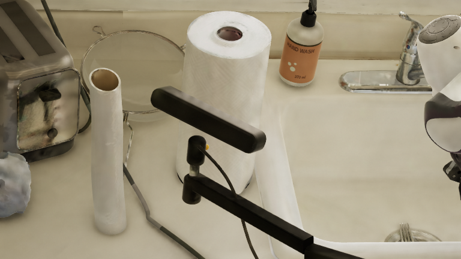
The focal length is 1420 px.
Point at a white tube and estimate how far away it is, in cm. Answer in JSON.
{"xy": [111, 211], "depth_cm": 222.2}
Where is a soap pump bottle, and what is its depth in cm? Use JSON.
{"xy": [305, 60], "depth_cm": 255.8}
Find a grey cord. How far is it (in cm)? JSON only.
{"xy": [130, 177], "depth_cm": 231.0}
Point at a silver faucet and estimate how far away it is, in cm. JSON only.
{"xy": [359, 78], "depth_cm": 262.3}
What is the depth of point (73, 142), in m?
2.411
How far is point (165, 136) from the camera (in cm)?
246.3
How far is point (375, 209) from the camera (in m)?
2.658
